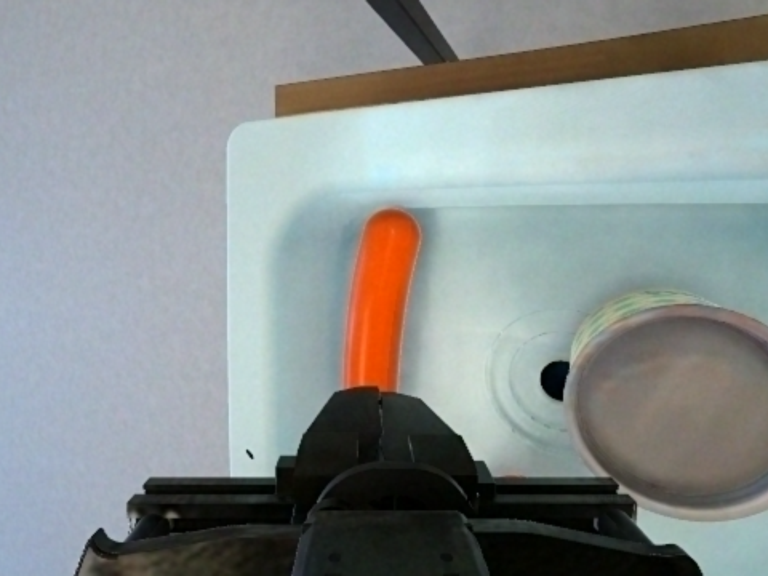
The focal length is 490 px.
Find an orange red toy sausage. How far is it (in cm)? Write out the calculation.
Pixel: (388, 304)
Opposite edges: (349, 295), (406, 304)
Span in pixels = sqrt((406 - 349)^2 + (304 - 295)^2) = 58 px
Real span ≈ 2.5 cm
Distance = focal length * real span / span in pixels = 490 * 2.5 / 58 = 21.1 cm
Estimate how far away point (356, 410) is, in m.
0.121
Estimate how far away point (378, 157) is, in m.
0.169
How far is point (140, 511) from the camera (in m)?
0.095
